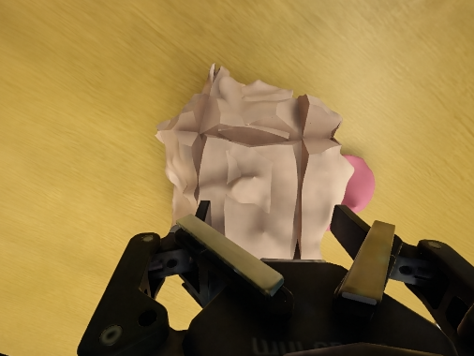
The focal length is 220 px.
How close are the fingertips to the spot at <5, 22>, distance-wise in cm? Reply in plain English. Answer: Estimated at 31.5 cm.
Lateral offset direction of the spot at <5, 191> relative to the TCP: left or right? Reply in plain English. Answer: Looks like left.
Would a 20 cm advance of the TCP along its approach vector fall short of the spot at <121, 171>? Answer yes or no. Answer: No.
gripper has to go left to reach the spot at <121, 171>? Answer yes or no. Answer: Yes.
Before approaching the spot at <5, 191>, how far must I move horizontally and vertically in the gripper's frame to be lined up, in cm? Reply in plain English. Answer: Move the gripper 32.7 cm to the left and 3.6 cm down.
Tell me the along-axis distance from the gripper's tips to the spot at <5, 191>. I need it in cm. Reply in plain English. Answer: 10.8 cm in the pointing direction.
